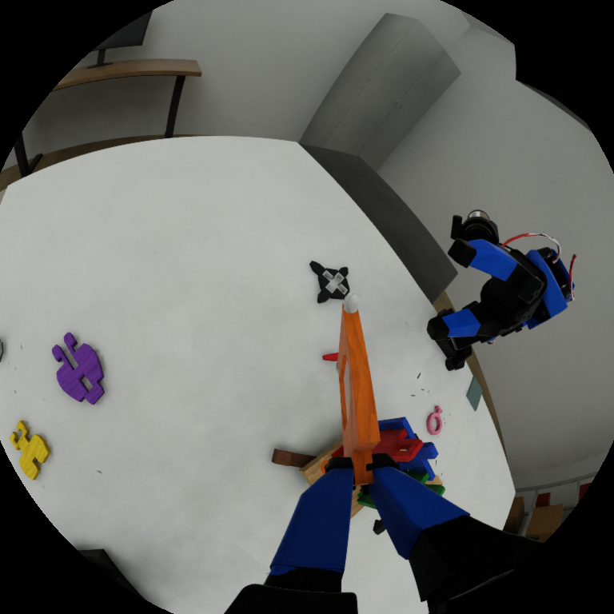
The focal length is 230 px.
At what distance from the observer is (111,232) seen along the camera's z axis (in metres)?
0.201

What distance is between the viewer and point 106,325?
164 millimetres

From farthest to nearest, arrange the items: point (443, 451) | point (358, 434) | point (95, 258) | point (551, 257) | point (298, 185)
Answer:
1. point (298, 185)
2. point (443, 451)
3. point (95, 258)
4. point (551, 257)
5. point (358, 434)

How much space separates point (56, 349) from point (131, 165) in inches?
12.21

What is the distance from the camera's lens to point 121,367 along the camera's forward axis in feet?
0.515

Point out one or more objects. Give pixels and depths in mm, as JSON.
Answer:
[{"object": "star", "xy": [341, 284], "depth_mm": 320}, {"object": "purple plate", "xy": [77, 392], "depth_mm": 119}]

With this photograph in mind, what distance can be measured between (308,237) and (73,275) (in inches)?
12.90

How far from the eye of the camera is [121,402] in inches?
5.65

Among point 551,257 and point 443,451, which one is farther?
point 443,451

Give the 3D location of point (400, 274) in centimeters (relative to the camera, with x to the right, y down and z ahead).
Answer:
(18.5, -6.4, 42.5)

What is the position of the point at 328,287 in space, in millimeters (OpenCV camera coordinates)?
(29, -27, 316)

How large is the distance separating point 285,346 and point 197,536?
22.0cm

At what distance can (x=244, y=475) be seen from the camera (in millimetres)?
165

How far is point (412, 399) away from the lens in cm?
29.4

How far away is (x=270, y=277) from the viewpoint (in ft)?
0.917

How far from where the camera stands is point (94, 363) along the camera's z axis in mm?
139

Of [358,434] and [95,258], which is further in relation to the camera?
[95,258]

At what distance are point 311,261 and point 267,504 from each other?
0.998ft
